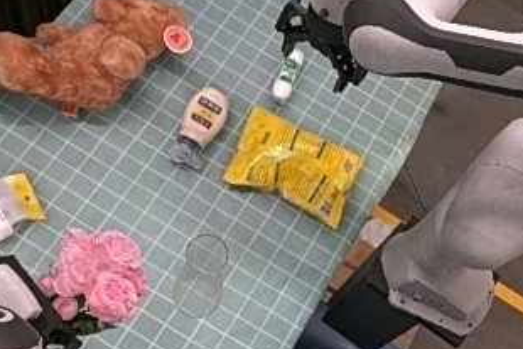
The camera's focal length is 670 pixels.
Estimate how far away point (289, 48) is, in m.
0.99
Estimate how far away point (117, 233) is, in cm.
81.8
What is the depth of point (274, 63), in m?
1.39
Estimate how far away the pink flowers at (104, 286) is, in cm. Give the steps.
Real size ≈ 10.8 cm
Edges: (59, 259), (137, 306)
Size in pixels = sqrt((137 - 59)^2 + (306 - 259)^2) = 91 px
Depth = focal length * real size / size in pixels = 670 * 10.8 / 91 = 79.5 cm
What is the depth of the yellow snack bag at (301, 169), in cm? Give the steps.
Real size ≈ 23.5 cm
Edges: (237, 142), (350, 191)
Size in pixels = sqrt((350 - 237)^2 + (191 - 142)^2) = 123 px
Depth = focal length * real size / size in pixels = 670 * 23.5 / 123 = 128.0 cm
